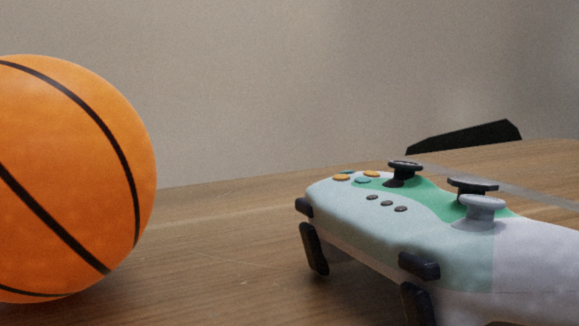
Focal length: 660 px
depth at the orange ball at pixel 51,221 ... 26.5 centimetres
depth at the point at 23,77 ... 27.7 centimetres
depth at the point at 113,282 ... 33.8 centimetres
